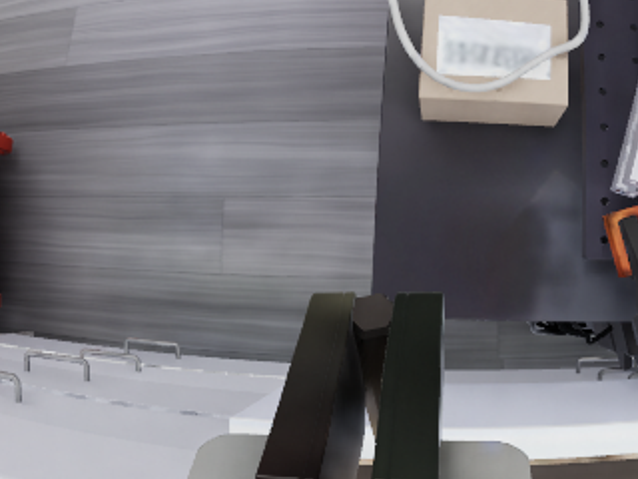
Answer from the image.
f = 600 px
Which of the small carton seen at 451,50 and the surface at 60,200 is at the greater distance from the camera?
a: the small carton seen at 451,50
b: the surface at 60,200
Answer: b
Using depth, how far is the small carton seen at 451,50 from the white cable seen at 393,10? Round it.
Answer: 4 cm
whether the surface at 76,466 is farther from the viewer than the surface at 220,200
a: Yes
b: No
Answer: b
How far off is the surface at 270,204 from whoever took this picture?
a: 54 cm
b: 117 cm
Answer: b
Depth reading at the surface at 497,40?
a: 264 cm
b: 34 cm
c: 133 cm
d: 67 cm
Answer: b
